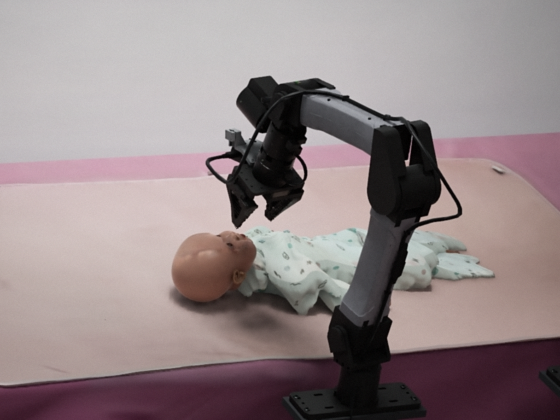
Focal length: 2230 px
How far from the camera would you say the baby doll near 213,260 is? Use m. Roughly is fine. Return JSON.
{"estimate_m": 3.6}
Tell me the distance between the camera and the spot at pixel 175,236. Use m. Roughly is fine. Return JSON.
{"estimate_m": 3.9}
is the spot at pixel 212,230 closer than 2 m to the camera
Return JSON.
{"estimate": false}
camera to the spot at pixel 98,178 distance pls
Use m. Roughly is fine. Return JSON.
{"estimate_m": 4.1}
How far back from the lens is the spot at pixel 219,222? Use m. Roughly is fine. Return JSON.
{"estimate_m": 4.0}
